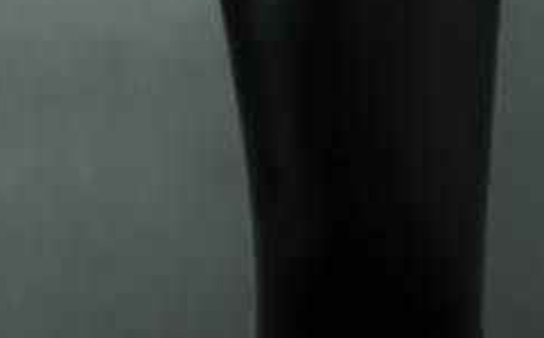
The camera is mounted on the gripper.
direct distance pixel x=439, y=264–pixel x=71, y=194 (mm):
87
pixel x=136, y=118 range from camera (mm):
207
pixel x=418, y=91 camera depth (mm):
128
